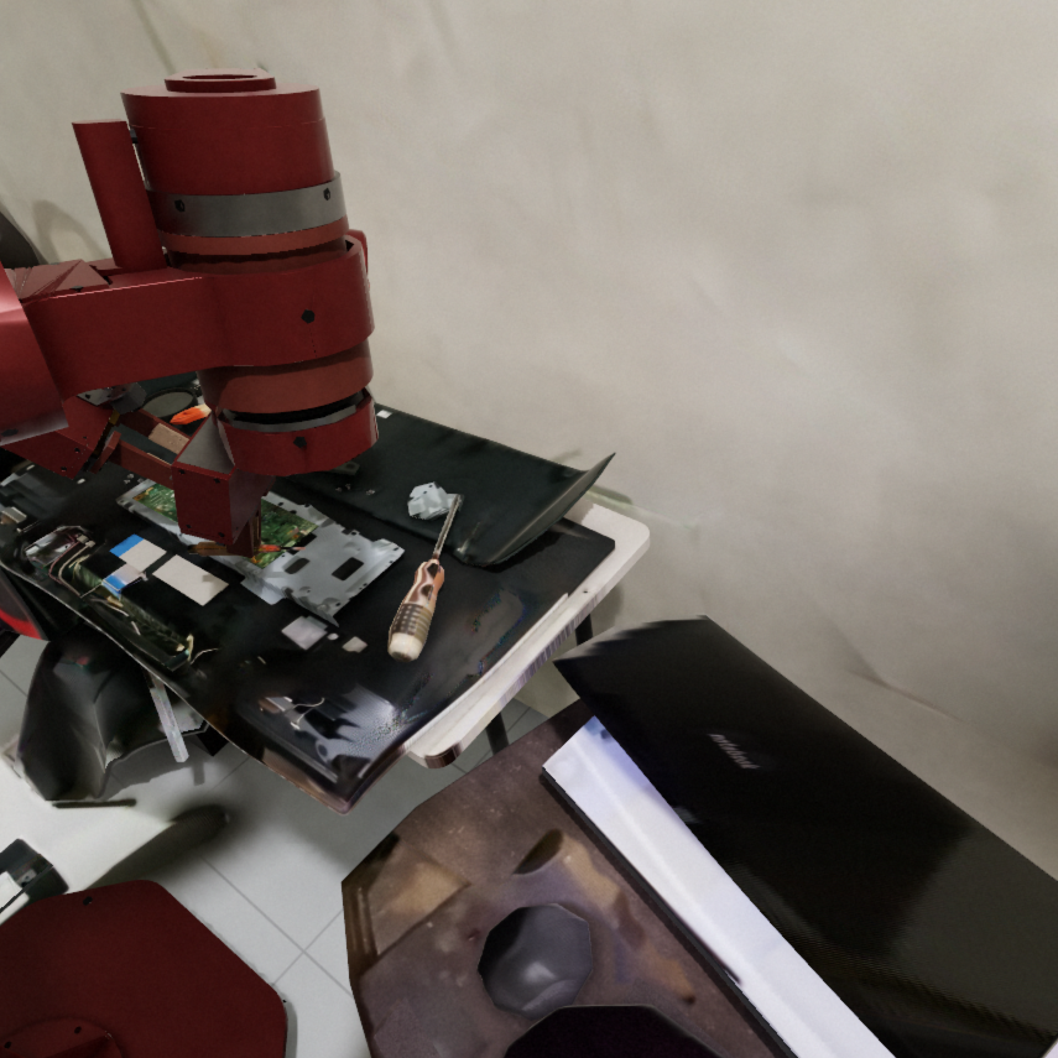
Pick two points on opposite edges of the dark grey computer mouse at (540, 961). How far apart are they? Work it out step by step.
Physical size ≈ 9.9 cm
Opposite edges: (476, 968), (591, 957)
Apparent size = √((591 − 476)² + (968 − 957)²) = 116 px
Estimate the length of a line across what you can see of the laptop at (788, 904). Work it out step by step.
Physical size ≈ 24.4 cm
Opposite edges: (728, 984), (897, 760)
Apparent size = √((897 − 728)² + (984 − 760)²) = 281 px
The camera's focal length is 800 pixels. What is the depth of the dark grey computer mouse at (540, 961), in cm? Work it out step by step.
Distance from the camera = focal length × physical size / apparent size = 800 × 9.9 / 116 = 68.3 cm
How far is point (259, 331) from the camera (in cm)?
29.3
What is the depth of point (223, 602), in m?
0.826
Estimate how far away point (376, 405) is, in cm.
106.3
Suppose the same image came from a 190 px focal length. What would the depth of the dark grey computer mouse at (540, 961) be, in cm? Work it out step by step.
Distance from the camera = focal length × physical size / apparent size = 190 × 9.9 / 116 = 16.2 cm
